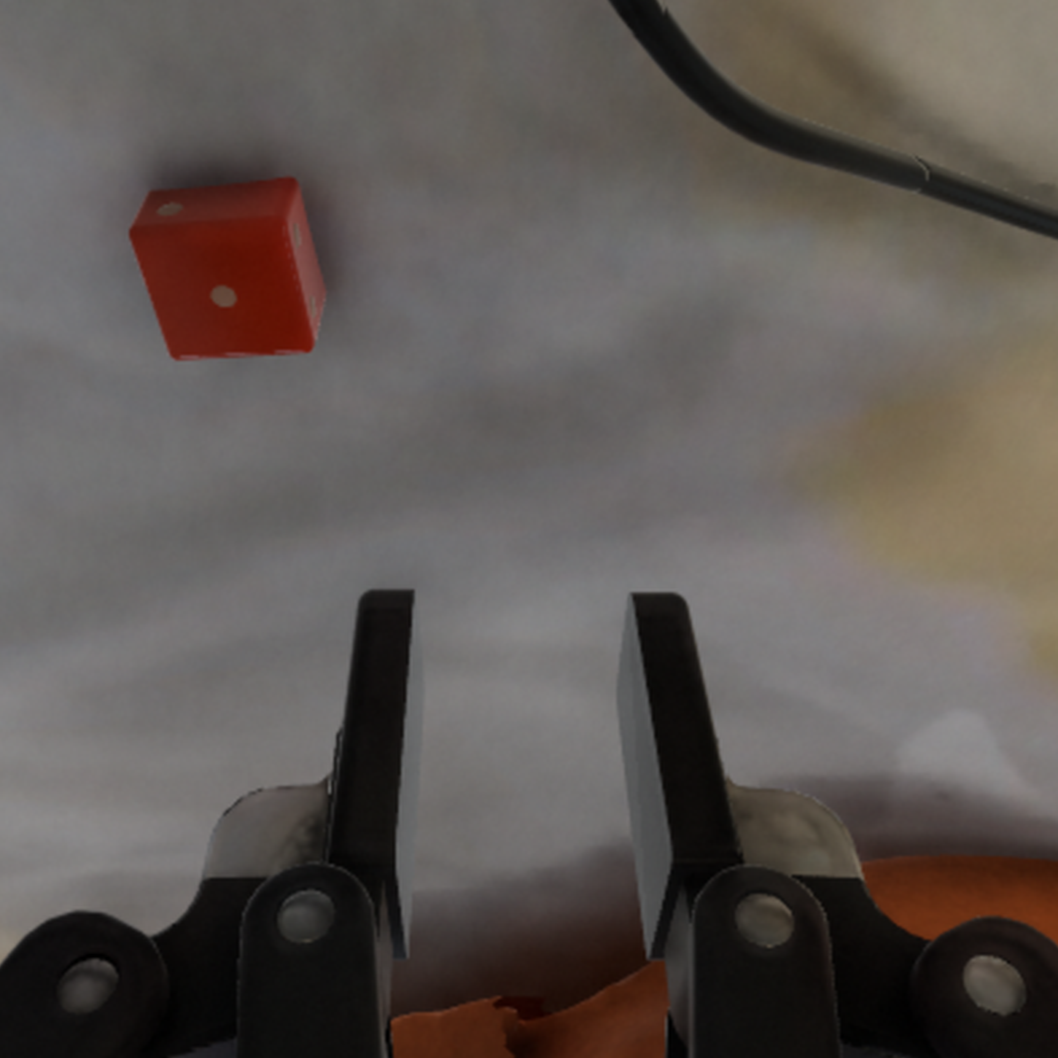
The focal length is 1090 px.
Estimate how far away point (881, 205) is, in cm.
13.2
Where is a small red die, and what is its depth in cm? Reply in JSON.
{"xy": [232, 300], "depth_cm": 11.3}
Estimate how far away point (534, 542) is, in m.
0.162
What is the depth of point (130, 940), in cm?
9.6
